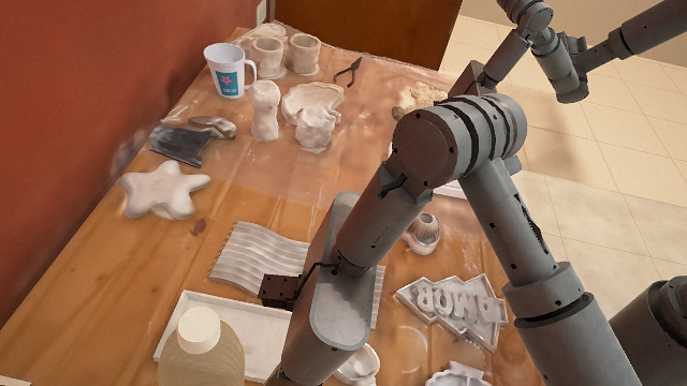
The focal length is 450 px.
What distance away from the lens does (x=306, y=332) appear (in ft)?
1.074

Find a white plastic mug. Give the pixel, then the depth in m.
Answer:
(225, 61), 0.997 m

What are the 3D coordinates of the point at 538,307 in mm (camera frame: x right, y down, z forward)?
(120, 70, 274)

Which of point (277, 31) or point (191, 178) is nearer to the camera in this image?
point (191, 178)

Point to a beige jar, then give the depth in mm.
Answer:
(301, 61), 1086 mm

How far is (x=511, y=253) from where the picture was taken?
286 mm

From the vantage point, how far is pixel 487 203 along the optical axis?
11.39 inches

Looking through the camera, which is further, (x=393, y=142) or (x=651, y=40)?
(x=651, y=40)

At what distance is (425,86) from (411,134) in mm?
890

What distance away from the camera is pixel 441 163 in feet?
0.883

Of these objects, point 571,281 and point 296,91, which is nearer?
point 571,281

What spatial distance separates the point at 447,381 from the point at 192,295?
37.0 cm

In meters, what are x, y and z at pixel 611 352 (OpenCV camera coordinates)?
(0.160, 0.095, 0.265)

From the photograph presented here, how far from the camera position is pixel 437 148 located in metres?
0.268

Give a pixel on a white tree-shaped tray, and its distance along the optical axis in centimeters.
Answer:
[459,327], 67.1 centimeters

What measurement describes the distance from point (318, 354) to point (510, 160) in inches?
7.87

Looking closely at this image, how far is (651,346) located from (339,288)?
720mm

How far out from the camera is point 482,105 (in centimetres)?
28.8

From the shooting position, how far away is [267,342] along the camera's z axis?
1.977 feet

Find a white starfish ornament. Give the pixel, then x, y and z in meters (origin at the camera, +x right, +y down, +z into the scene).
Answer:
(150,186), at (-0.323, -0.012, 0.746)

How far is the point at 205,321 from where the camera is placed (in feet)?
1.142
